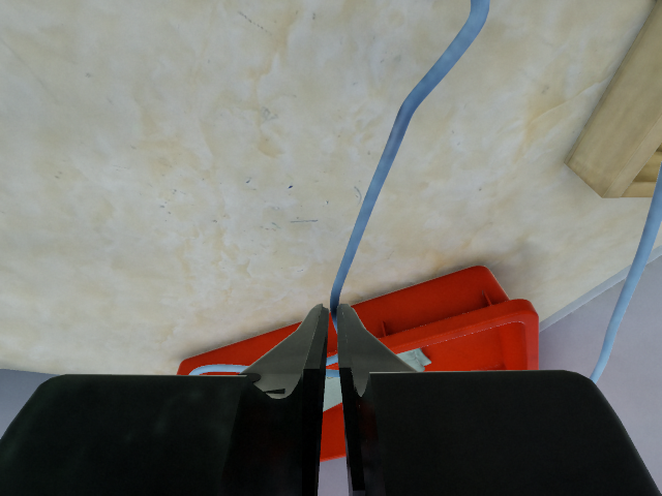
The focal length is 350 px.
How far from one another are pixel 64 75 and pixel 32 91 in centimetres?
2.6

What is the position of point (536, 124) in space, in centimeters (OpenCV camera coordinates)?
(15.9, -9.6, 26.9)

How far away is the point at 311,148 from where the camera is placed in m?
0.268

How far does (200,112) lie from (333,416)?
0.535 m

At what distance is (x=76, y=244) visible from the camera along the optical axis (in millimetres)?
315

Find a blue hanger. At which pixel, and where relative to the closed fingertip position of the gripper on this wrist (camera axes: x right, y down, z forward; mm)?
(472, 26), offset (28, -65, -68)

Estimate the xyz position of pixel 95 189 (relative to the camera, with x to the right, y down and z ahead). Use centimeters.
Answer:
(-18.8, -4.7, 27.8)

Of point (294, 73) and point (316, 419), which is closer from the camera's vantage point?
point (316, 419)

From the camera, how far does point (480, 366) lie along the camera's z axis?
21.62 inches

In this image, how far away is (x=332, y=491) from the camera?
24.29 inches

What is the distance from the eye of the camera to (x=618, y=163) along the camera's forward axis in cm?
24.5

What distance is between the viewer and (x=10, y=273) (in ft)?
1.094

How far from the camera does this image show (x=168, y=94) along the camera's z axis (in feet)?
0.762

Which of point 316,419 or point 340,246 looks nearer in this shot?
point 316,419

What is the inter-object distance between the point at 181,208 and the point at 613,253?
17.83 inches

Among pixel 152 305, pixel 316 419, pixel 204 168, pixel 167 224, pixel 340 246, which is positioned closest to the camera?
pixel 316 419

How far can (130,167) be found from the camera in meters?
0.267

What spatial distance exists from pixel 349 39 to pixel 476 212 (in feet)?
0.632
